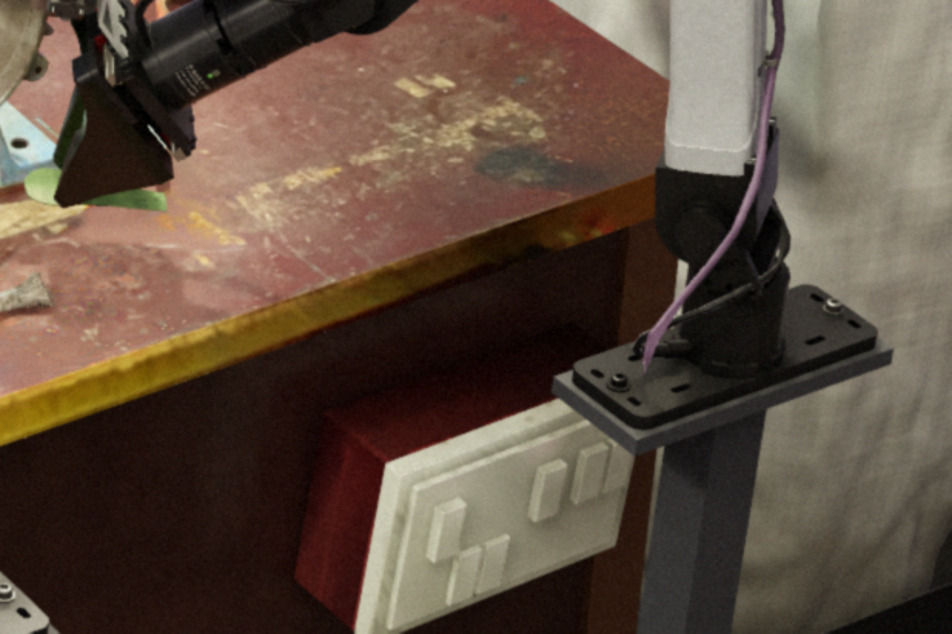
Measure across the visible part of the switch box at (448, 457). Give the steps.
Real size ≈ 15.6 cm
Endpoints: (419, 377), (498, 593)
Apparent size = √((498 − 419)² + (593 − 377)²) = 230 px
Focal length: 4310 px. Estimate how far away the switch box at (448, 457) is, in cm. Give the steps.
Depth = focal length × real size / apparent size = 4310 × 15.6 / 230 = 292.3 cm
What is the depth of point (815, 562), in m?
4.005
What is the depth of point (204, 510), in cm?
285.4
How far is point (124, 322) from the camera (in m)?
2.670
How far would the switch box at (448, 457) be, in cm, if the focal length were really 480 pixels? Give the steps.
Depth = focal length × real size / apparent size = 480 × 15.6 / 230 = 32.6 cm
